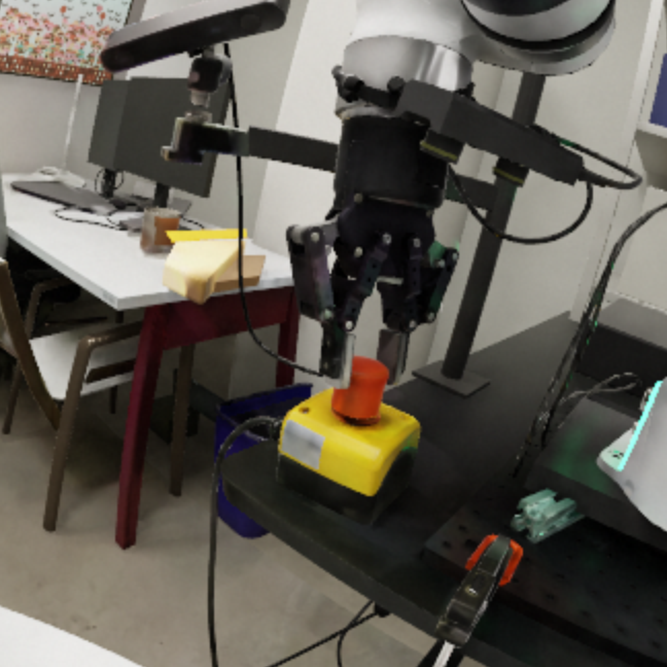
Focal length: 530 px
Operator: depth from camera for the emergency stop button at pixel [369, 379]
Report lengths in millimetres.
Robot: It's roughly 346 mm from the lens.
Operator: What distance is the spot at [361, 600] from the camera at, in millimetres?
Robot: It's roughly 1312 mm from the lens.
Operator: What's the depth to the spot at [598, 651], in millimetres?
Robot: Estimated at 250 mm.
Operator: Please tell me the depth of the spot at [221, 602] as seen from the camera. Report lengths in millimetres.
Robot: About 1210 mm.
Operator: dist the spot at [420, 655] to the emergency stop button at pixel [369, 379], in millimetres?
Robot: I get 1131 mm.
Operator: I want to know how far the spot at [221, 602] is from the spot at [101, 124]. Report lengths in millimetres.
Robot: Somewhere around 1763 mm.
Operator: Which has the larger depth value, the spot at [420, 655] or the spot at [101, 124]?
Robot: The spot at [101, 124] is further.
